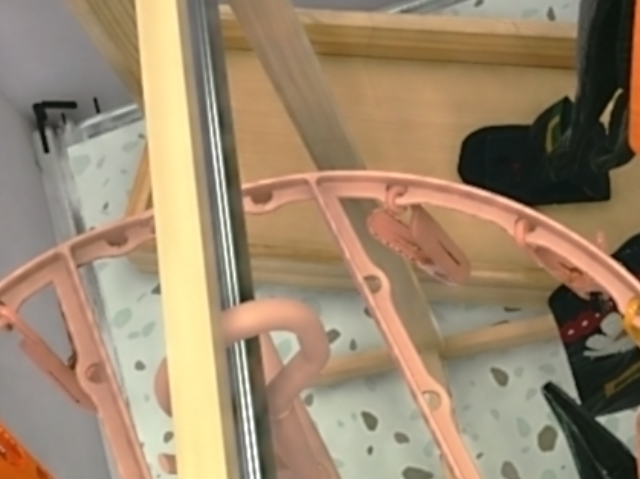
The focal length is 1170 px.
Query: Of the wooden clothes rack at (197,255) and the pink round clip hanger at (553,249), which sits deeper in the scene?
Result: Comparing the pink round clip hanger at (553,249) and the wooden clothes rack at (197,255), the more distant object is the pink round clip hanger.
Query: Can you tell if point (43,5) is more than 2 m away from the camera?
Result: nope
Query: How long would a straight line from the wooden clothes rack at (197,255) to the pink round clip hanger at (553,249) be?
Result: From the wooden clothes rack at (197,255) to the pink round clip hanger at (553,249) it is 0.247 m.
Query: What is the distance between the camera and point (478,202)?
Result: The distance from the camera to point (478,202) is 0.530 m.
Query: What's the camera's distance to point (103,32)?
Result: The z-distance from the camera to point (103,32) is 0.858 m.
